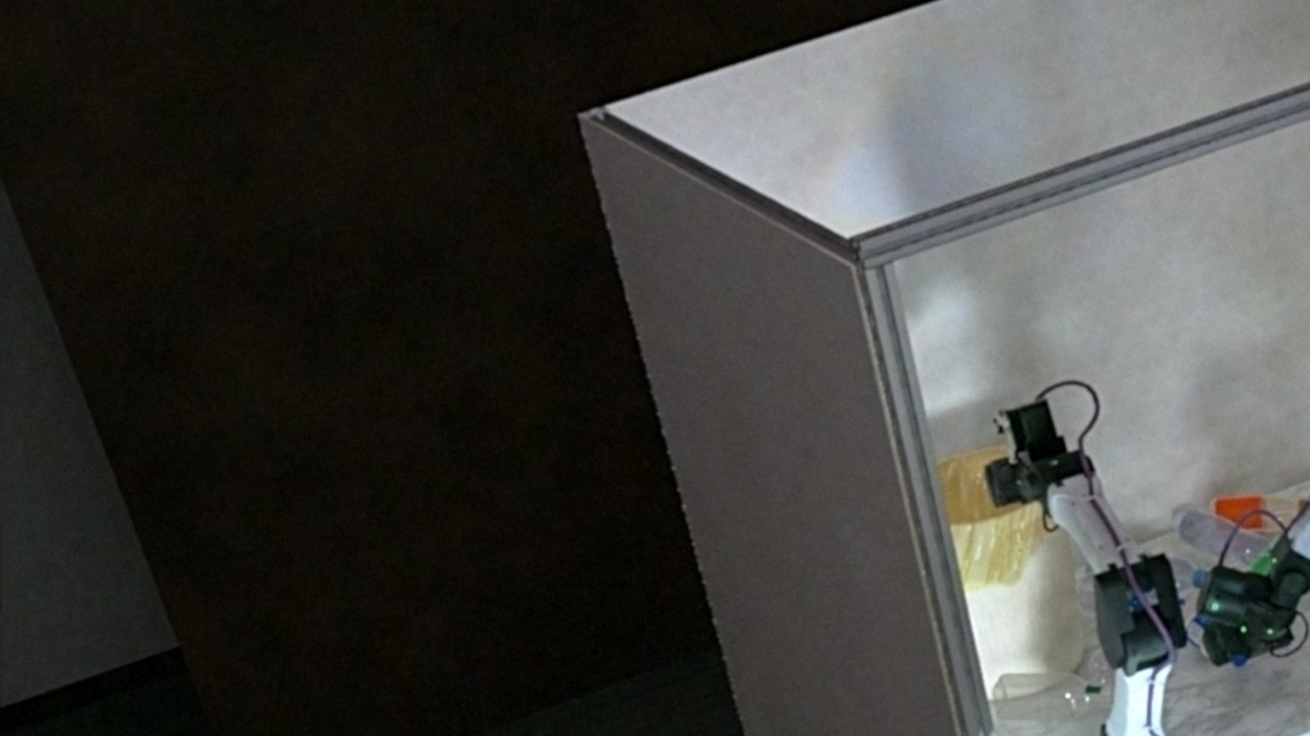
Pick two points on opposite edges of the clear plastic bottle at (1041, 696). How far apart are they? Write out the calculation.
Actual size ≈ 17.0 cm
Endpoints: (993, 696), (1109, 696)
Size in the image = 1109 − 993 = 116 px
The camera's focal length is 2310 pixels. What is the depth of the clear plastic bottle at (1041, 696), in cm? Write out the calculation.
Depth = focal length × actual size ÷ size in the image = 2310 × 17.0 ÷ 116 = 338.5 cm
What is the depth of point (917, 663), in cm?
260.3
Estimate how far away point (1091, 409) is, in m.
3.690
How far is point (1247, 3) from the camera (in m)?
3.542
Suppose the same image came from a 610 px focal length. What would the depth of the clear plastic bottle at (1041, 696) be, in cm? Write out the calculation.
Depth = focal length × actual size ÷ size in the image = 610 × 17.0 ÷ 116 = 89.4 cm
